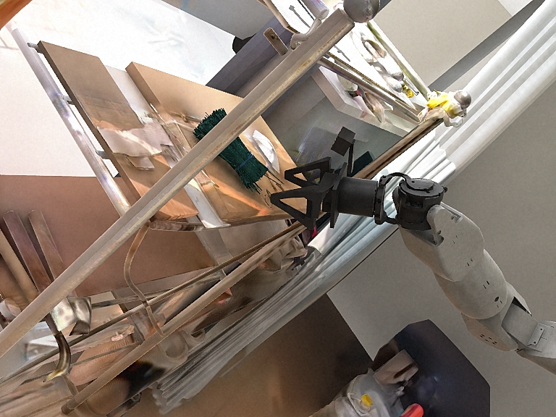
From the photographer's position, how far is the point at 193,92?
1.034 meters

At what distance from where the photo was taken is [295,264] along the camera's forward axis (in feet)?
4.789

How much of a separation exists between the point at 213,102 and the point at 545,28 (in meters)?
0.802

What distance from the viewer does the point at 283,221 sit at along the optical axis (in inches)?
53.64

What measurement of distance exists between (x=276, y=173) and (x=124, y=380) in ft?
2.599

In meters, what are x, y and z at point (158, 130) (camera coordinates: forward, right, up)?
(0.838, -0.172, 0.112)

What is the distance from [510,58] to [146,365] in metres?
1.171

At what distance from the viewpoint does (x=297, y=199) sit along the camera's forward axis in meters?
1.093

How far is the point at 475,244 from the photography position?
36.39 inches

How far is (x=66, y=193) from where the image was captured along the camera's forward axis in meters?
1.065

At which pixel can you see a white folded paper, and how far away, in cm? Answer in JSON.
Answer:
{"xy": [263, 140], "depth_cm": 111.5}

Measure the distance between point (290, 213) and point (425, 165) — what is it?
0.652 metres

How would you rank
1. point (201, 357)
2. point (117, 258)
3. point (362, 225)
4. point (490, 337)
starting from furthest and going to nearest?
point (201, 357) → point (362, 225) → point (490, 337) → point (117, 258)

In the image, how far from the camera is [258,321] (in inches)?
64.09

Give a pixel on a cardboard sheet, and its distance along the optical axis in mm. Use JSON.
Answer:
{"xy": [79, 73], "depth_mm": 782}

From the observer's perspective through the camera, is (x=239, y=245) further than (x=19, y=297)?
Yes

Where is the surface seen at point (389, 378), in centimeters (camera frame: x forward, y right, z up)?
(233.9, 44.5, -68.0)

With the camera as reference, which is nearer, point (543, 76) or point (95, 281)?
point (95, 281)

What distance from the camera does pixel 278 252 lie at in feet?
4.354
